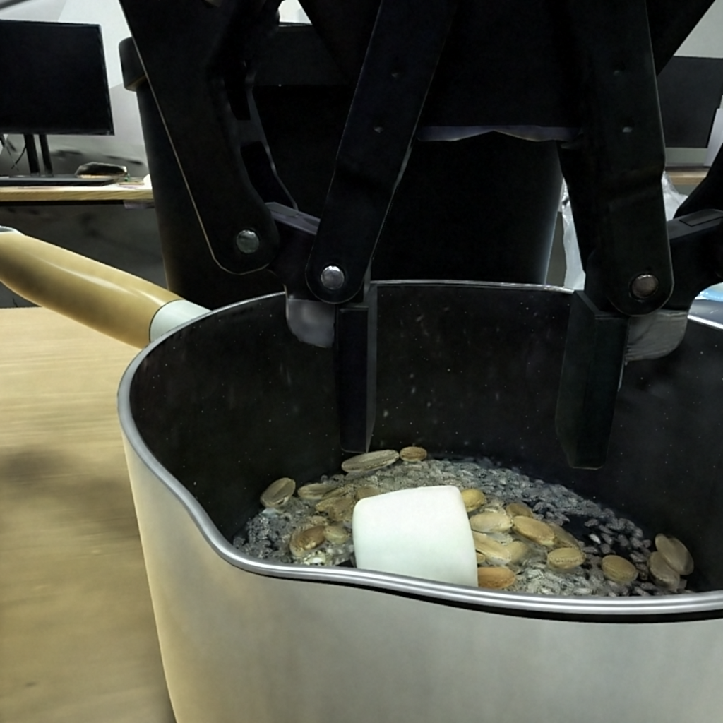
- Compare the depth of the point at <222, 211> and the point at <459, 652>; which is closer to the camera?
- The point at <459, 652>
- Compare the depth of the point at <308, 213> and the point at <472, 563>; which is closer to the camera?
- The point at <472, 563>
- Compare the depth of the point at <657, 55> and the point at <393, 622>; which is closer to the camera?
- The point at <393, 622>
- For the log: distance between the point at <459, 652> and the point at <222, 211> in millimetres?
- About 89 millimetres
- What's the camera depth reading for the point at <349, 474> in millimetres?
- About 225 millimetres
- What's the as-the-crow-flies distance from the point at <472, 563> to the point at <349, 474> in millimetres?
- About 82 millimetres
